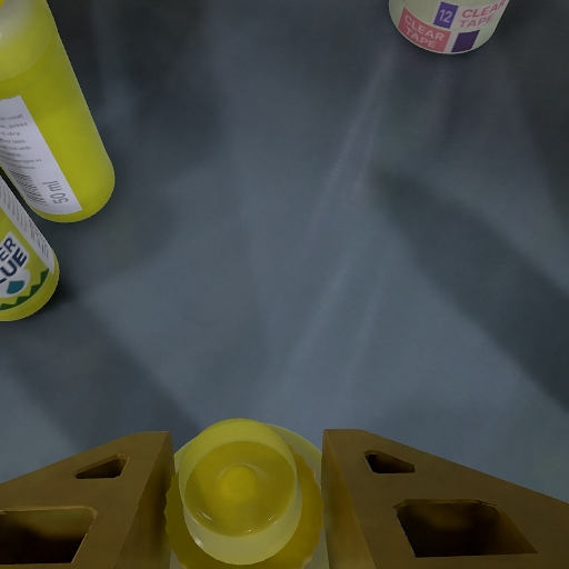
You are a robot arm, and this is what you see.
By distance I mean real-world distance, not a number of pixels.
Measure how far point (20, 49) and point (355, 485) are from each other. 14 cm
Measure how far point (35, 242) and point (436, 520) are from each other. 17 cm
Measure how far point (363, 505) and point (53, 173) are from each other. 17 cm
Estimate the distance from the camera to point (398, 481). The camera is 8 cm from point (398, 481).
distance from camera to point (363, 505)? I'd estimate 7 cm.
